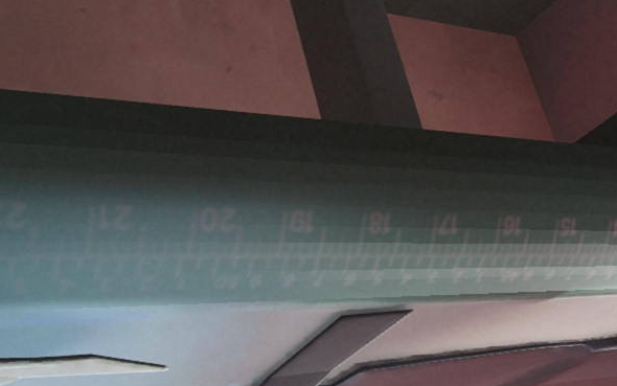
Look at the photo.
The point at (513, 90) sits 153.3cm from the camera.
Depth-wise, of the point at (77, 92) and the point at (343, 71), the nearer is the point at (343, 71).
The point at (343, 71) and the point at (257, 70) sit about 63.5cm from each other.
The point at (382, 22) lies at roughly 64.9cm from the camera.
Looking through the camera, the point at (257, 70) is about 125.6cm away.
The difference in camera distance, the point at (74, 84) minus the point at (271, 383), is 79.0cm.
